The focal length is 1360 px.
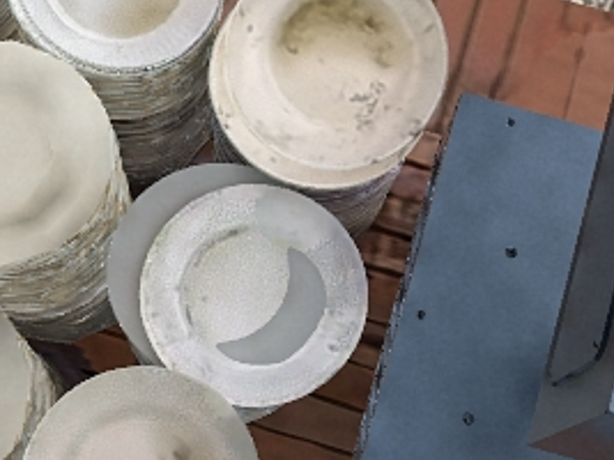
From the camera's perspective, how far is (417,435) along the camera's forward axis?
1.426 m

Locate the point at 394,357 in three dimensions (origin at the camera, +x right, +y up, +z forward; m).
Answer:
(0.093, -0.136, 1.445)

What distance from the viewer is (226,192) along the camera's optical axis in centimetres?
141.6

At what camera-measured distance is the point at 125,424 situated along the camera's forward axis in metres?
1.357

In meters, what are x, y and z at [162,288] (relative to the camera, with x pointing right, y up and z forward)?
(-0.148, -0.060, 1.392)

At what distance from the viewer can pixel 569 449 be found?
39.10 inches

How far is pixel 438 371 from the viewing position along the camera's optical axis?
1.443 m

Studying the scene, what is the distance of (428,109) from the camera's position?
142.2 cm

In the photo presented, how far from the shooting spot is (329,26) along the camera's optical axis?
1452 mm

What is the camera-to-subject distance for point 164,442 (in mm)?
1359

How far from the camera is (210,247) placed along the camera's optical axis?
1.415 meters
